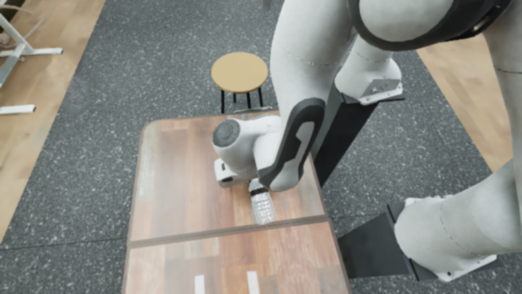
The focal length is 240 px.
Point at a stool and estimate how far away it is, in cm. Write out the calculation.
Pixel: (240, 66)
Endpoints: (216, 84), (267, 76)
Size in the image = √((267 - 216)² + (84 - 76)²) = 52 px
Actual size ≈ 29.5 cm
Depth = focal length · actual size / size in the image = 240 · 29.5 / 52 = 136.2 cm
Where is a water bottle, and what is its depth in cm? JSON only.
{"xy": [264, 217], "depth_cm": 66.9}
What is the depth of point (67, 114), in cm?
174.8
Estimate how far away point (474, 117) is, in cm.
183.3
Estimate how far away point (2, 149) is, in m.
1.60
